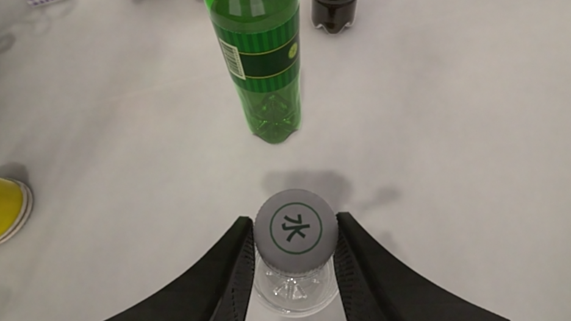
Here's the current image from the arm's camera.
1. camera to the green soda bottle at (254, 18) distance pls
[inches]
6.8 inches
2. camera to the clear water bottle at (300, 238) distance pls
[inches]
4.1 inches
3. camera to the spot at (227, 143) distance pls
[inches]
12.9 inches
4. camera to the paper cup at (14, 231) distance pls
[inches]
11.7 inches
5. camera to the spot at (446, 33) distance pls
[inches]
14.9 inches
6. camera to the spot at (568, 222) distance pls
[inches]
10.6 inches
7. Camera-to-spot at (2, 153) range in inches?
13.5 inches
